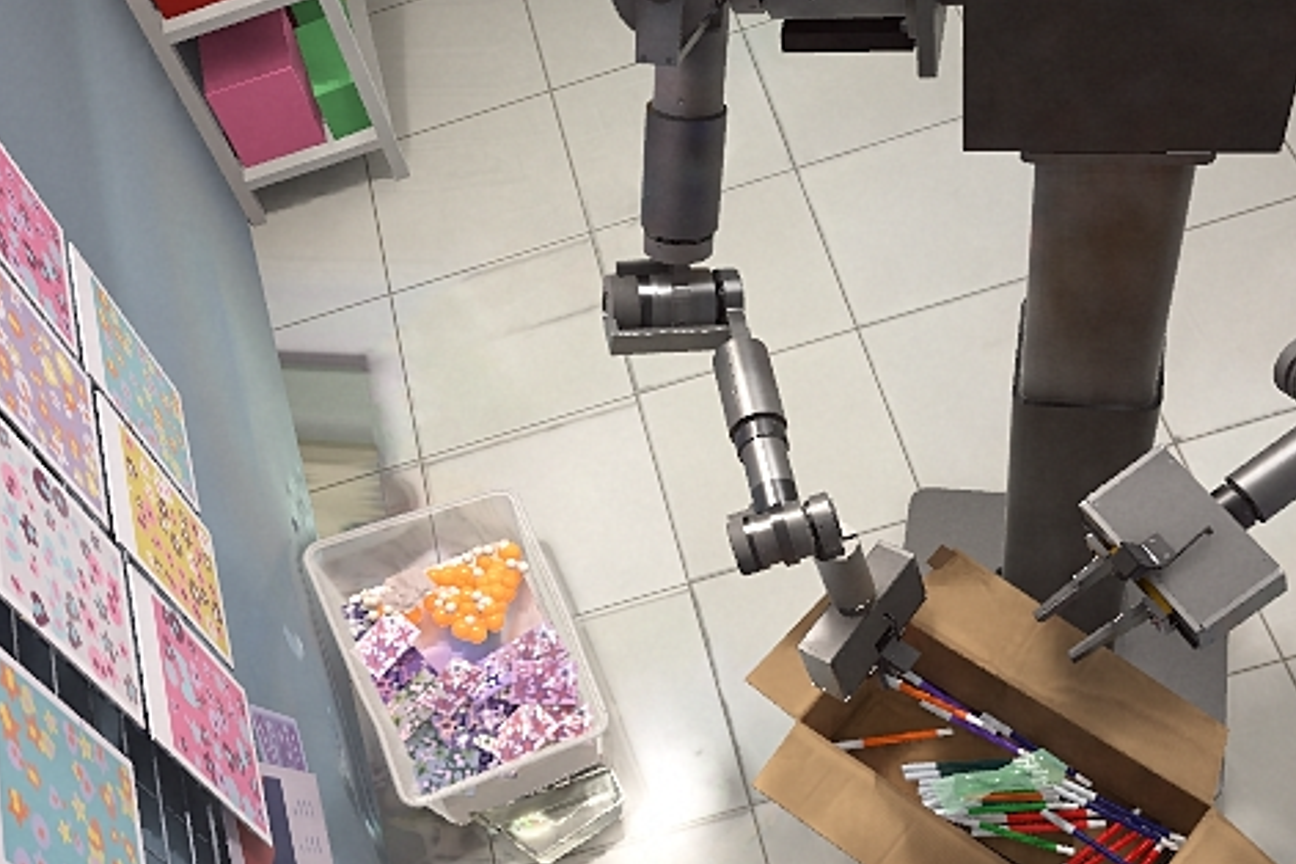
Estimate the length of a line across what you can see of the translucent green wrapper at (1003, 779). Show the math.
True span ≈ 15.2 cm
Edge pixels: (938, 797), (1064, 764)
Span in the image = sqrt((1064 - 938)^2 + (797 - 764)^2) = 130 px
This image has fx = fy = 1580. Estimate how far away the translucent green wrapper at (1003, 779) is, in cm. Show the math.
Depth = focal length * true span / span in the image = 1580 * 15.2 / 130 = 184.7 cm
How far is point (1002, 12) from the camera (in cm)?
131.3
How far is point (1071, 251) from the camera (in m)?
1.562
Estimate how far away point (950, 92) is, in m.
3.020
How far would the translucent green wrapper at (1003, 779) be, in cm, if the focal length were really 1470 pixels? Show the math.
Depth = focal length * true span / span in the image = 1470 * 15.2 / 130 = 171.9 cm
